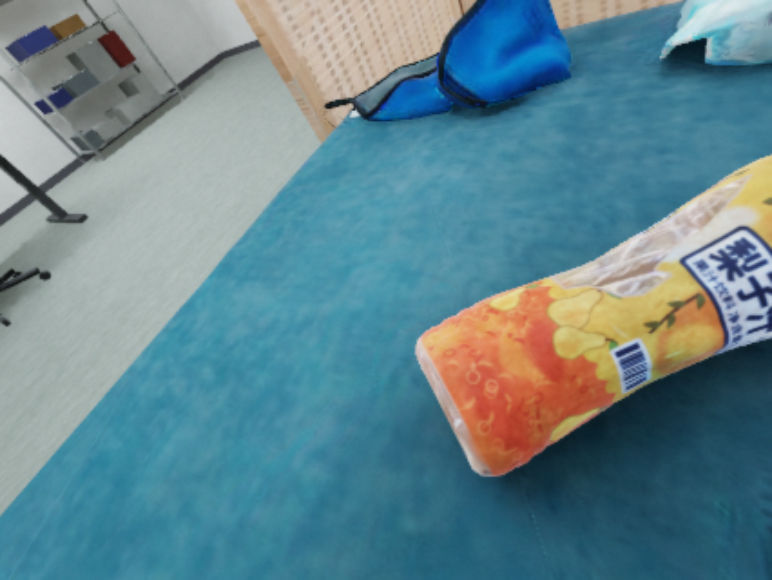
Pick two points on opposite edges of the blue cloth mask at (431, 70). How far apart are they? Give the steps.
True span ≈ 29.9 cm
Opposite edges: (324, 106), (557, 29)
Apparent span = √((557 − 324)² + (106 − 29)²) = 245 px
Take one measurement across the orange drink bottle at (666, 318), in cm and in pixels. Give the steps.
True span ≈ 5.4 cm
Opposite edges: (627, 239), (690, 364)
Apparent span = √((690 − 627)² + (364 − 239)²) = 140 px
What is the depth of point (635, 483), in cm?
16.4
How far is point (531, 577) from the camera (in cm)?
15.6
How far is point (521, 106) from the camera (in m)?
0.394
